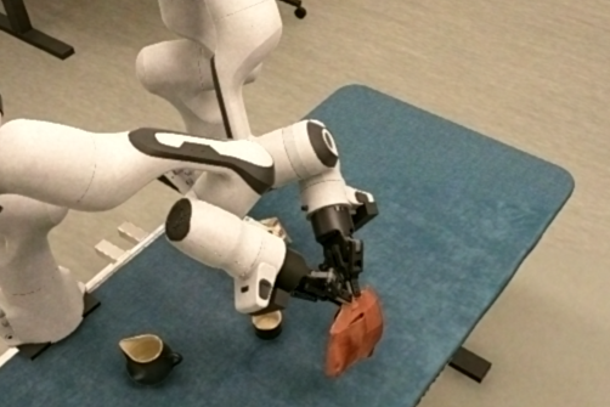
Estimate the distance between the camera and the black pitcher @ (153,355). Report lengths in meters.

1.51 m

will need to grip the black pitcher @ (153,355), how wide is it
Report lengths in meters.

0.11 m

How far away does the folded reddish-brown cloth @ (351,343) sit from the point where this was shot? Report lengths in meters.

1.34 m

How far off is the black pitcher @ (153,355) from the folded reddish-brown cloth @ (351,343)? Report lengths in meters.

0.43 m

